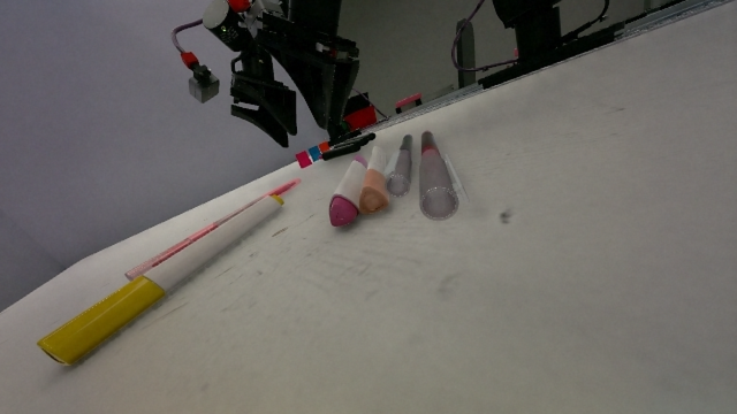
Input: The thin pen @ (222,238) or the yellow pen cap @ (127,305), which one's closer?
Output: yellow pen cap
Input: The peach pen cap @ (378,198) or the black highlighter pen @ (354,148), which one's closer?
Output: peach pen cap
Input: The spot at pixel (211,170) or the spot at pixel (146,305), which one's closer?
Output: spot at pixel (146,305)
